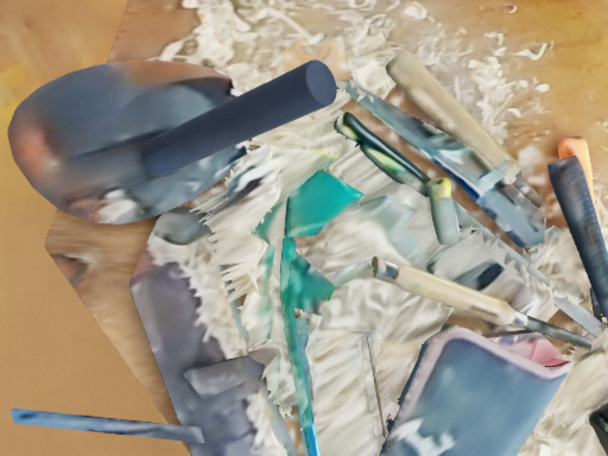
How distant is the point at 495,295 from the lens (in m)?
0.584

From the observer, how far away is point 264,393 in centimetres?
57.8

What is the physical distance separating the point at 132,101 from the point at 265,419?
0.302m

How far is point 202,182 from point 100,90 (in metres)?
0.115

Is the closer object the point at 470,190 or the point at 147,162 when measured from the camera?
the point at 147,162

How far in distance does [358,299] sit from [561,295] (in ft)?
0.607

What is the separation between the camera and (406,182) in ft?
1.864

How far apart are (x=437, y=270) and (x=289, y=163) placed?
0.169 metres

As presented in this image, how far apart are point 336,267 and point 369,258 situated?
3.2cm

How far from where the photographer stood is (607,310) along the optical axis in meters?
0.566

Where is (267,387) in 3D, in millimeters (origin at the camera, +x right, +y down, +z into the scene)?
(-33, 144, 578)

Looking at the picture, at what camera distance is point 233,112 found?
1.536ft

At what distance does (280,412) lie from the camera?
0.579 m

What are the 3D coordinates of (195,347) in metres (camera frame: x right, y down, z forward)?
(-0.094, 0.104, 0.555)

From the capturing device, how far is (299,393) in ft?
1.876

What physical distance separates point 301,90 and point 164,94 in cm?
17.1

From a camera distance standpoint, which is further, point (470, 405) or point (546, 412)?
point (546, 412)

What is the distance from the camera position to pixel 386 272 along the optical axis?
0.559m

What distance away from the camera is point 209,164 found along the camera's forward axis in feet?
1.827

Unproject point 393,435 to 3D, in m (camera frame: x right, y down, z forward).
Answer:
(0.079, 0.182, 0.563)

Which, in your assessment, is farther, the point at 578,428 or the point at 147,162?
the point at 578,428
